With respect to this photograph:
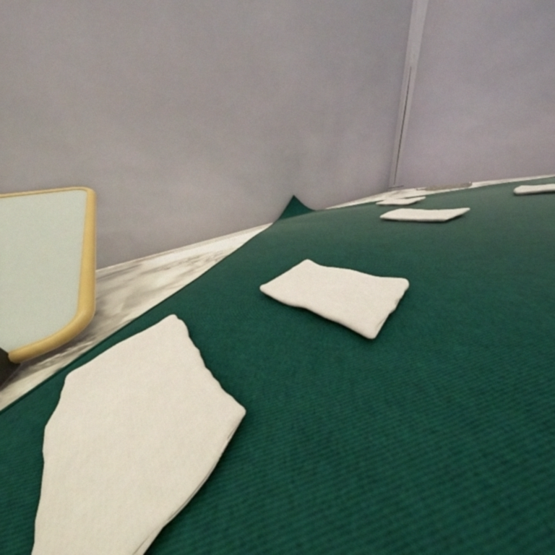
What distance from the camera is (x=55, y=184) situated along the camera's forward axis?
0.716 ft

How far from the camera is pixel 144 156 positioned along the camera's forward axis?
9.96 inches

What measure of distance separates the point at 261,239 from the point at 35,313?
0.210 m

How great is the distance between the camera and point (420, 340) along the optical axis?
62 mm

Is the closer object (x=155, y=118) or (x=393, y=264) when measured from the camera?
(x=393, y=264)

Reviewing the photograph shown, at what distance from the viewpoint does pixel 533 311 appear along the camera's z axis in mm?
65

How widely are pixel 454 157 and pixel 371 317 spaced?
72.1 cm

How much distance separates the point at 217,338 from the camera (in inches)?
3.15

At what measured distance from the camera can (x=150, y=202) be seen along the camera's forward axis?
27.4cm

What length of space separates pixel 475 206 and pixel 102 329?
16.49 inches

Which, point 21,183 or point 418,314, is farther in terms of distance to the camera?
point 21,183

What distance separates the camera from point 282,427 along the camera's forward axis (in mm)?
46

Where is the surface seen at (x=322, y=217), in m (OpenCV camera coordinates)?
(0.092, -0.121, 0.326)

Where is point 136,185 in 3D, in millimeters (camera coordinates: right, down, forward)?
(-227, -148, 259)

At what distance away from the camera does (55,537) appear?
32 millimetres

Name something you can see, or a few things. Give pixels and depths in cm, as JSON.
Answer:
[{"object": "white gauze", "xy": [366, 316], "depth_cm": 6.8}]

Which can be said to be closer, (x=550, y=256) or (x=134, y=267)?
(x=550, y=256)

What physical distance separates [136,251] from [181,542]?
0.356 m
